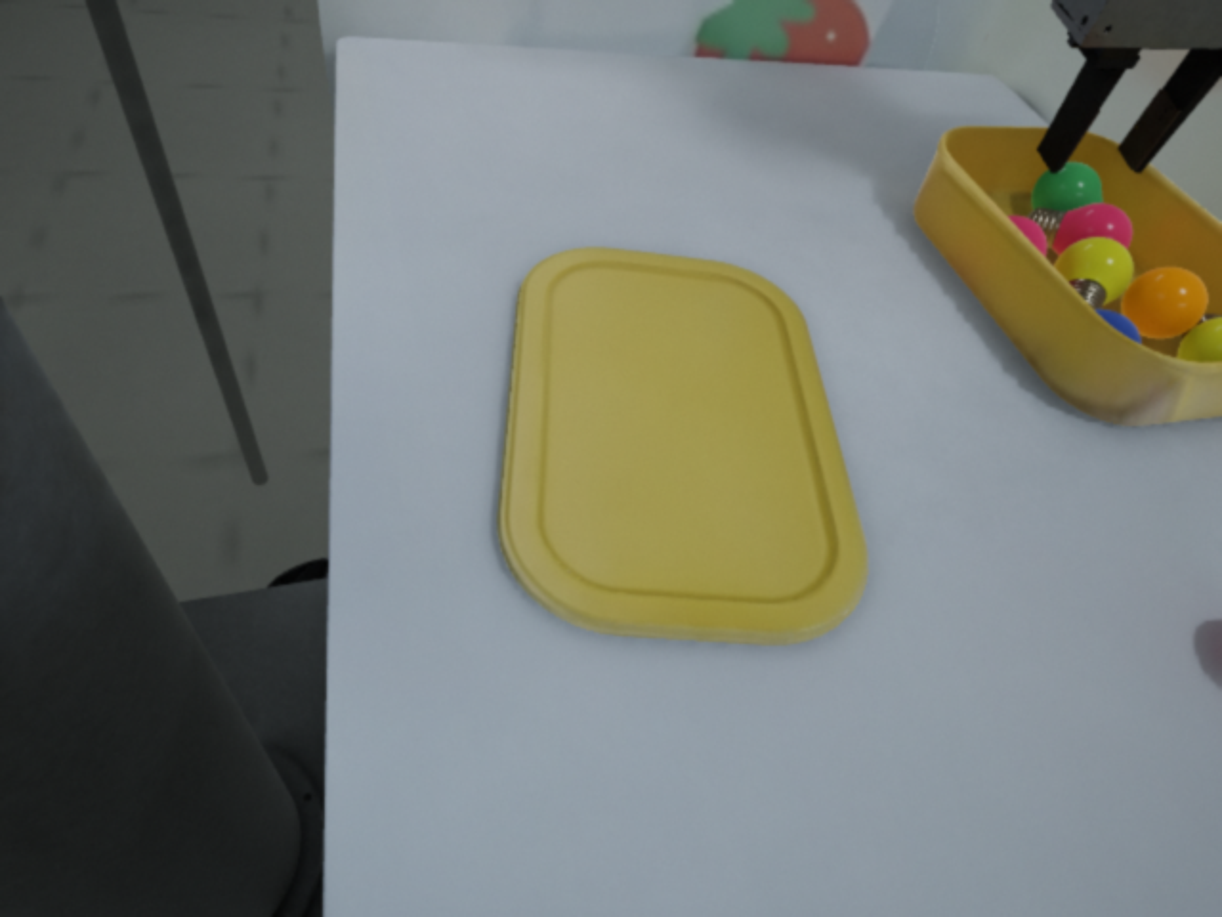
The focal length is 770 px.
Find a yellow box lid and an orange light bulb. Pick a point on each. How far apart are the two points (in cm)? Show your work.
Yellow box lid: at (694, 533), depth ≈ 33.4 cm
Orange light bulb: at (1173, 306), depth ≈ 45.6 cm
Difference across the image ≈ 32.3 cm
Depth difference = 45.6 - 33.4 = 12.2 cm
Straight-line distance = √(difference across the image² + depth difference²) = √(32.3² + 12.2²) = 34.5 cm
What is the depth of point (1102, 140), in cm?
54.9
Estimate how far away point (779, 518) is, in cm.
34.7
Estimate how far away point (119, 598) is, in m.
0.29
